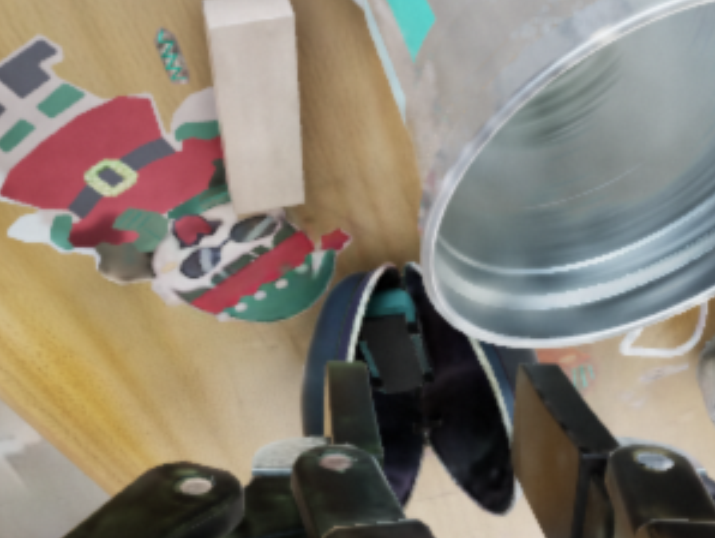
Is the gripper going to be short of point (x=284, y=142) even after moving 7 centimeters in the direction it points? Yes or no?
yes
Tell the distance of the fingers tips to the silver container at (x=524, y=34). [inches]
2.8 inches
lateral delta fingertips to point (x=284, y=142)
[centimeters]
left by 2.9 centimeters
